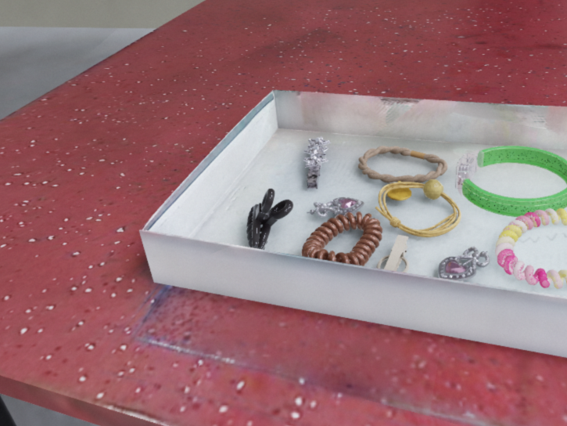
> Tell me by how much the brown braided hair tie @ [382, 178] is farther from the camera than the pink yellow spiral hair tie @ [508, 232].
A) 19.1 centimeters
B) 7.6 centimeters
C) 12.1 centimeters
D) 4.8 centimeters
B)
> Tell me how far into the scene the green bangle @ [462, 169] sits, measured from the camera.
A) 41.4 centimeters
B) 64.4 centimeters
A)
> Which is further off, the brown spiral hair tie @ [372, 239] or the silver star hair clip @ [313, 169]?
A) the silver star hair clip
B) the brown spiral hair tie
A)
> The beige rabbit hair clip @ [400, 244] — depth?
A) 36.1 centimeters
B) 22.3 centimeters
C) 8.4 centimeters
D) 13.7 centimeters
A)
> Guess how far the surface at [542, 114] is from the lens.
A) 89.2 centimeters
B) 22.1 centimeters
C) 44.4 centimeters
C)
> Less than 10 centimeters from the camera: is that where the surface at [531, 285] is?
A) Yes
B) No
B)
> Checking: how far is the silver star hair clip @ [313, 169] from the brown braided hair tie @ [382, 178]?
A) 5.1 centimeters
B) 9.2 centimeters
A)
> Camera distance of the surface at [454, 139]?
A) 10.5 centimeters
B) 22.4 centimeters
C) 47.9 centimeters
C)
